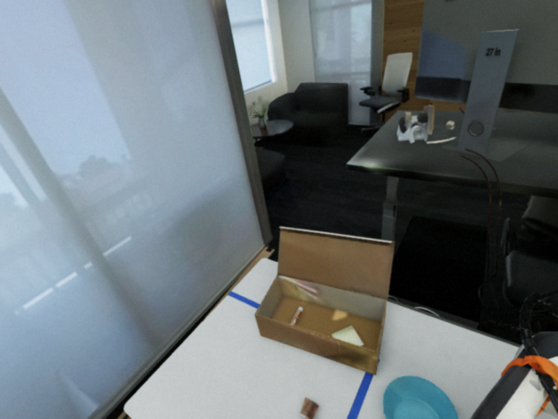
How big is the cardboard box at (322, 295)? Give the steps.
True size: about 40.0 cm
Opposite edges: (313, 353), (333, 232)
Size in pixels = sqrt((333 - 313)^2 + (353 - 232)^2) = 123 px
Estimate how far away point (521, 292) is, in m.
1.287
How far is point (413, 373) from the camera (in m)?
0.872
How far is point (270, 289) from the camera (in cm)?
107.4
